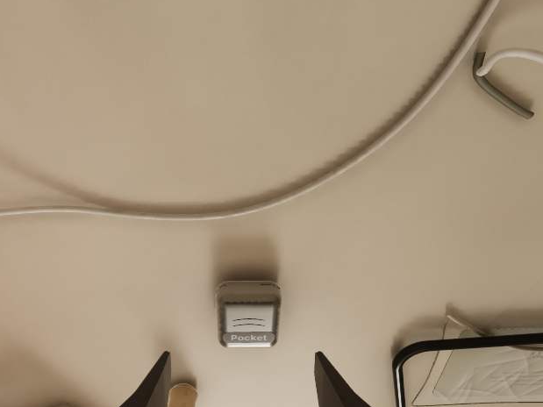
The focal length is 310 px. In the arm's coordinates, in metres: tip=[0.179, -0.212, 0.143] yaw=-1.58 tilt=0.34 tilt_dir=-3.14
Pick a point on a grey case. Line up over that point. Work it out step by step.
Grey case: at (246, 322)
Spot straight below the gripper: (240, 293)
Offset right in the picture: about 0.003 m
Offset up in the picture: about -0.019 m
Picture right, in the arm's axes = (cos(yaw), sin(yaw)) = (cos(-1.58), sin(-1.58)) = (-0.009, -1.000)
Picture up, in the arm's axes = (-sin(yaw), cos(yaw)) = (1.000, -0.009)
Move = offset right * picture right + offset up * picture up = 0.003 * (-0.009, -1.000) + (-0.019) * (1.000, -0.009) = (-0.019, -0.003) m
New position = tip + move = (0.179, -0.212) + (-0.019, -0.003) = (0.160, -0.215) m
Length of the move = sqrt((-0.019)^2 + (-0.003)^2) = 0.019 m
Lined up already (within 0.02 m)? 0.019 < 0.02, so yes
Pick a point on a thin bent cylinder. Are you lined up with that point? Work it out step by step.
Thin bent cylinder: at (518, 110)
Spot straight below the gripper: (240, 293)
Offset right in the picture: about 0.127 m
Offset up in the picture: about 0.099 m
Picture right, in the arm's axes = (cos(yaw), sin(yaw)) = (cos(-1.58), sin(-1.58)) = (-0.009, -1.000)
Picture up, in the arm's axes = (-sin(yaw), cos(yaw)) = (1.000, -0.009)
Move = offset right * picture right + offset up * picture up = 0.127 * (-0.009, -1.000) + 0.099 * (1.000, -0.009) = (0.098, -0.128) m
New position = tip + move = (0.179, -0.212) + (0.098, -0.128) = (0.277, -0.340) m
Length of the move = sqrt(0.098^2 + (-0.128)^2) = 0.161 m
Lined up (within 0.02 m)? 0.161 >= 0.02, so no
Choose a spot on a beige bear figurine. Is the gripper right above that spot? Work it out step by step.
Beige bear figurine: at (182, 406)
Spot straight below the gripper: (240, 293)
Offset right in the picture: about -0.043 m
Offset up in the picture: about -0.106 m
Picture right, in the arm's axes = (cos(yaw), sin(yaw)) = (cos(-1.58), sin(-1.58)) = (-0.009, -1.000)
Picture up, in the arm's axes = (-sin(yaw), cos(yaw)) = (1.000, -0.009)
Move = offset right * picture right + offset up * picture up = -0.043 * (-0.009, -1.000) + (-0.106) * (1.000, -0.009) = (-0.106, 0.044) m
New position = tip + move = (0.179, -0.212) + (-0.106, 0.044) = (0.073, -0.168) m
Length of the move = sqrt((-0.106)^2 + 0.044^2) = 0.115 m
Lined up (within 0.02 m)? 0.115 >= 0.02, so no
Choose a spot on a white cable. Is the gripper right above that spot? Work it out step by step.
White cable: at (368, 151)
Spot straight below the gripper: (240, 293)
Offset right in the picture: about 0.062 m
Offset up in the picture: about 0.081 m
Picture right, in the arm's axes = (cos(yaw), sin(yaw)) = (cos(-1.58), sin(-1.58)) = (-0.009, -1.000)
Picture up, in the arm's axes = (-sin(yaw), cos(yaw)) = (1.000, -0.009)
Move = offset right * picture right + offset up * picture up = 0.062 * (-0.009, -1.000) + 0.081 * (1.000, -0.009) = (0.080, -0.063) m
New position = tip + move = (0.179, -0.212) + (0.080, -0.063) = (0.259, -0.275) m
Length of the move = sqrt(0.080^2 + (-0.063)^2) = 0.102 m
Lined up (within 0.02 m)? 0.102 >= 0.02, so no
